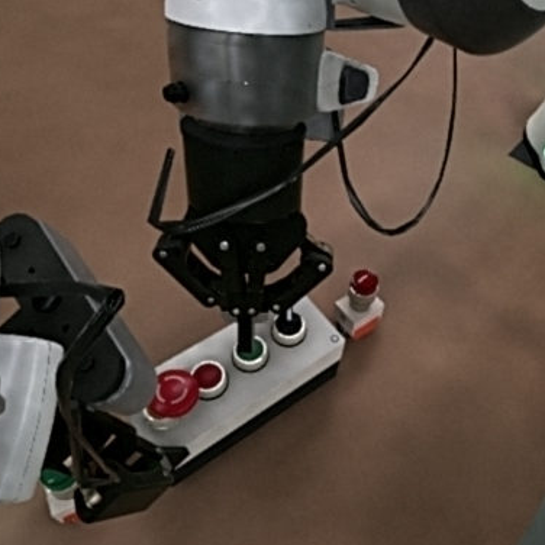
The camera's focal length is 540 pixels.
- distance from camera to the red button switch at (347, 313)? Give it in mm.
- 508 mm
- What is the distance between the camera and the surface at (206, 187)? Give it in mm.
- 330 mm
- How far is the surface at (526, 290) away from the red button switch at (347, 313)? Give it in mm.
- 219 mm
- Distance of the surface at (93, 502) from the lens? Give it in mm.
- 308 mm
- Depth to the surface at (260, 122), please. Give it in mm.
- 297 mm
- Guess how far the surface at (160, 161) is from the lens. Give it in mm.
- 696 mm
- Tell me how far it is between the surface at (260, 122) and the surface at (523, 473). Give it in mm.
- 375 mm
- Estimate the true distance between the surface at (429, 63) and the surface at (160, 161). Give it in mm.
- 455 mm
